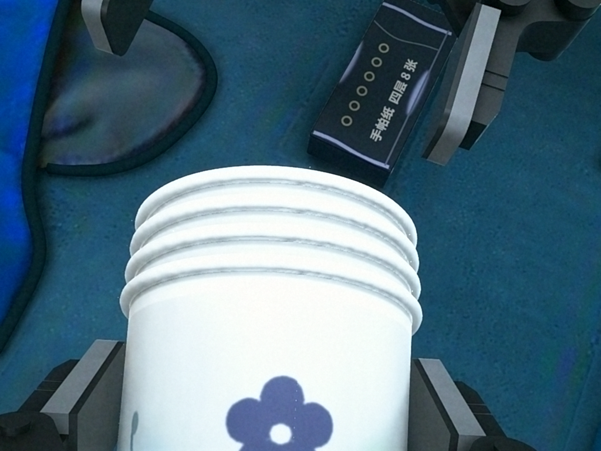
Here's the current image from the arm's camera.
The depth of the spot at pixel [116, 69] exceeds that of the spot at pixel [350, 194] by 24.8 cm.
The depth of the spot at pixel [4, 217] exceeds that of the spot at pixel [131, 301] by 20.2 cm.
The depth of the small black box at [359, 137] exceeds that of the spot at pixel [414, 290] by 21.1 cm.
The depth of the spot at pixel [130, 104] exceeds that of the spot at pixel [245, 204] by 24.8 cm.
The actual distance between the small black box at [359, 137] and the spot at pixel [4, 217] is close to 20.0 cm.
